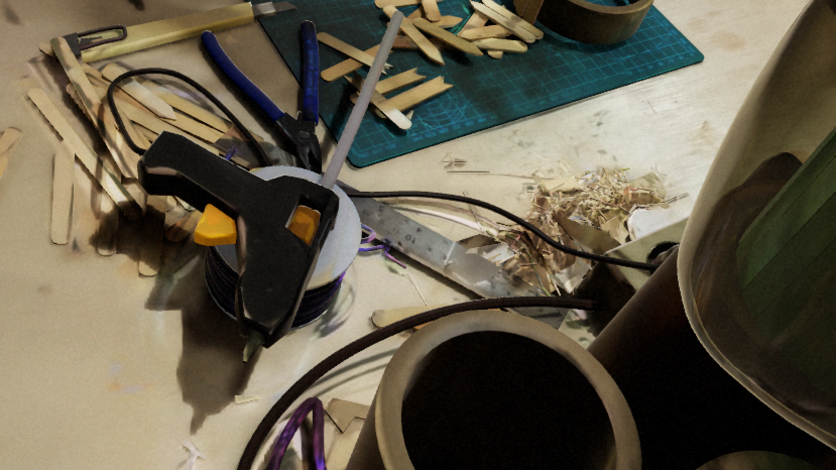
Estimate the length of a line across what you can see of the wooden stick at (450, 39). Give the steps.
Real size ~ 5.7 cm
Opposite edges: (413, 20), (482, 55)
Apparent size = sqrt((482 - 413)**2 + (55 - 20)**2) = 77 px
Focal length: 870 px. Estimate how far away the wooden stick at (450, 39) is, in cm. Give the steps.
Depth = focal length * real size / apparent size = 870 * 5.7 / 77 = 64.4 cm
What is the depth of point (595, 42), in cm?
62.9
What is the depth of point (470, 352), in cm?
33.9
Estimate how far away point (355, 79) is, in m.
0.577
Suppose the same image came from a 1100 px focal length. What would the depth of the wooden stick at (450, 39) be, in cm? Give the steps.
Depth = focal length * real size / apparent size = 1100 * 5.7 / 77 = 81.4 cm
